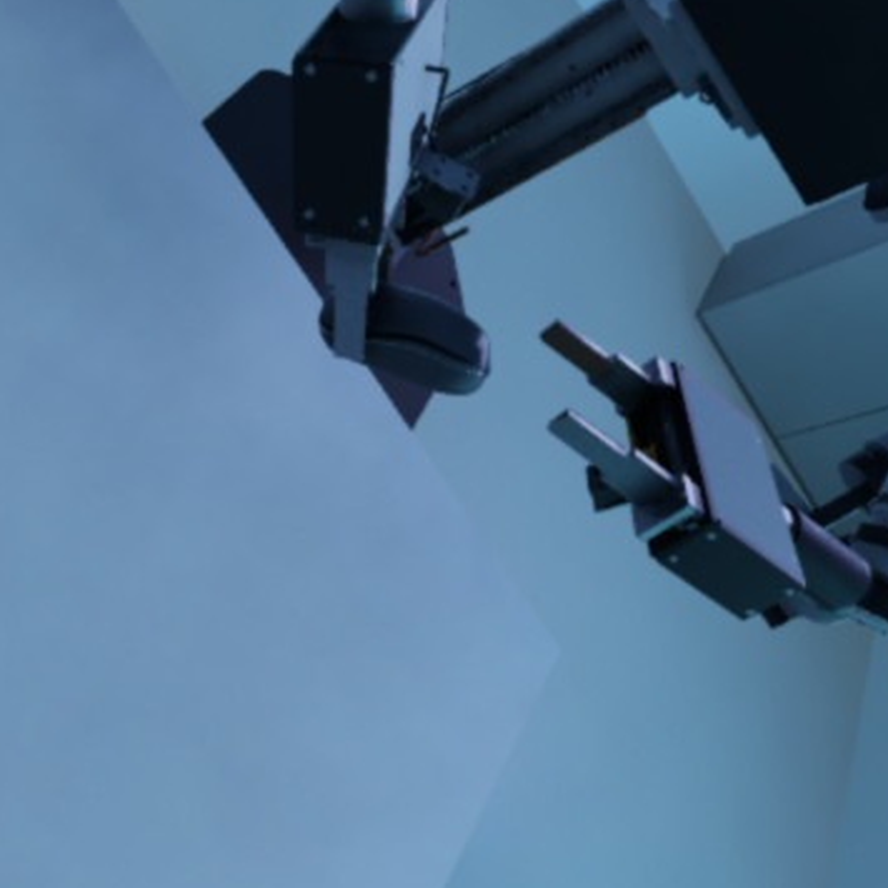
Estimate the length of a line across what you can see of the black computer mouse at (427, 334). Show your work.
Actual size ≈ 5.1 cm
Edge pixels: (410, 382), (441, 300)
Size in the image = √((441 - 410)² + (382 - 300)²) = 88 px
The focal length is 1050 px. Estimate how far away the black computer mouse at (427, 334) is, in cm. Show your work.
Depth = focal length × actual size / size in the image = 1050 × 5.1 / 88 = 60.9 cm
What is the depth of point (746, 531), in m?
0.594
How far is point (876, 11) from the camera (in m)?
0.897
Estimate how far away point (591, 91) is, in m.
1.341
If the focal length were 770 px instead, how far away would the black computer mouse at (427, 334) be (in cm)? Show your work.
Depth = focal length × actual size / size in the image = 770 × 5.1 / 88 = 44.6 cm
